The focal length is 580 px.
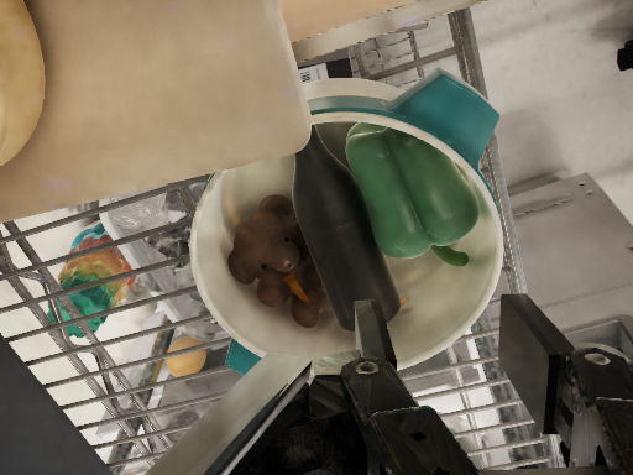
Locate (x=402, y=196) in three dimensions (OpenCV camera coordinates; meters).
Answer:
(0.035, -0.017, 0.235)

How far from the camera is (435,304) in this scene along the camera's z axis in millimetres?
272

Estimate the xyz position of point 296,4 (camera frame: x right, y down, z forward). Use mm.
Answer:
(-7, -80, 198)

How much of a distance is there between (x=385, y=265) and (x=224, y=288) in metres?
0.074

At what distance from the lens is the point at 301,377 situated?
116 mm

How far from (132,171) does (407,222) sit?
11.8 cm

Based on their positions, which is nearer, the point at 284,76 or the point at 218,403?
the point at 218,403

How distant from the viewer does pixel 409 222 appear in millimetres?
237

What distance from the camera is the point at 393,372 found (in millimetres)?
121

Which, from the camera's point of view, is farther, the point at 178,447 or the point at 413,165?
the point at 413,165

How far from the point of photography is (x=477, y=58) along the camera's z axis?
0.791 ft

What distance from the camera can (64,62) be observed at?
143 mm

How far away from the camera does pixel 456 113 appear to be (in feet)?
0.668

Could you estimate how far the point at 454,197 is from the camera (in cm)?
23.4

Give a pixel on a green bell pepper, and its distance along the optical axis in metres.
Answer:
[430, 201], 0.233 metres

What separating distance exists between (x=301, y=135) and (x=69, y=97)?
0.059m

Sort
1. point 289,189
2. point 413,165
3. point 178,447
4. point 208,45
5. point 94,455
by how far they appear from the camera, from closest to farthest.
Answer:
1. point 178,447
2. point 208,45
3. point 413,165
4. point 289,189
5. point 94,455

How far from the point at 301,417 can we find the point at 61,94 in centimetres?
10.0
